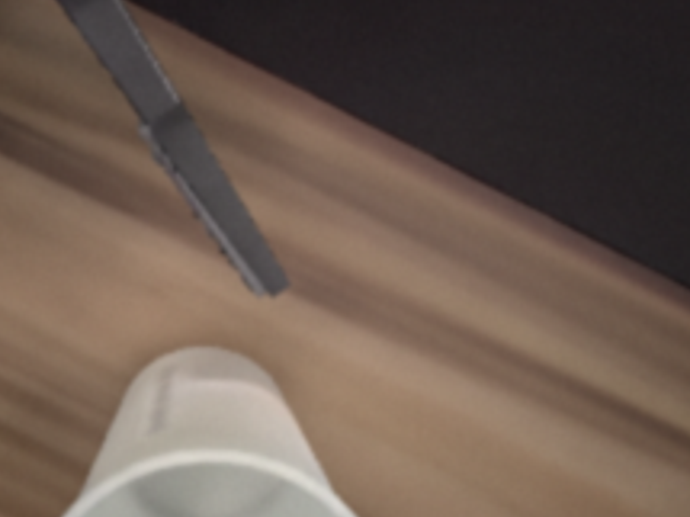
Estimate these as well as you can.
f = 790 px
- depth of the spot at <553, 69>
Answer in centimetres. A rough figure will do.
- ~102 cm
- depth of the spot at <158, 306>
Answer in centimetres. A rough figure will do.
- ~23 cm
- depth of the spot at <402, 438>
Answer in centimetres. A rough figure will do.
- ~26 cm
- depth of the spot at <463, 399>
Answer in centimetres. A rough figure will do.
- ~26 cm
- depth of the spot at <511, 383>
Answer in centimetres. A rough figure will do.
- ~26 cm
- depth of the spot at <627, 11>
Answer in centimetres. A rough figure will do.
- ~102 cm
